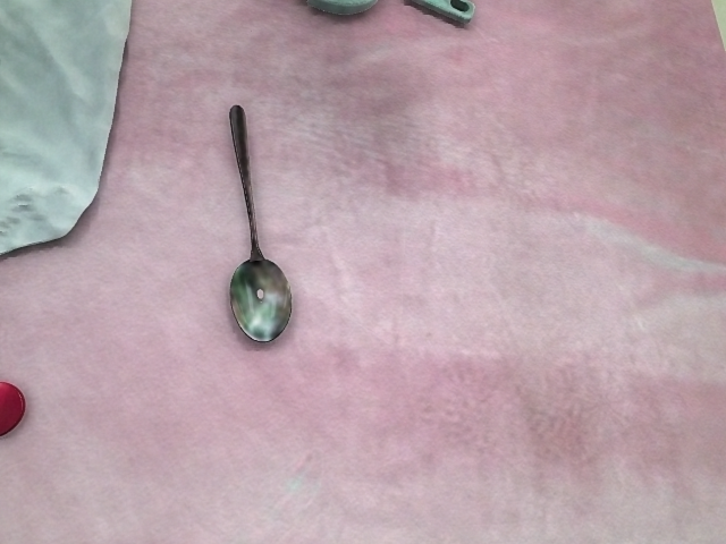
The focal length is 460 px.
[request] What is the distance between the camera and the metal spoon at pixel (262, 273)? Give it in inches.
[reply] 11.5 inches
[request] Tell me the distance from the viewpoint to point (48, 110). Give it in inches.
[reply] 11.3 inches
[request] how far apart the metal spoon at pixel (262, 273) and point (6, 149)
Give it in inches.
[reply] 6.6 inches
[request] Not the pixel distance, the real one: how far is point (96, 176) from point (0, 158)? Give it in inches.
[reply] 2.1 inches
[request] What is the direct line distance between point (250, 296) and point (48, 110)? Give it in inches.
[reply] 6.7 inches
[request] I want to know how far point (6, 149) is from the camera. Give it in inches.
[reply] 10.8 inches
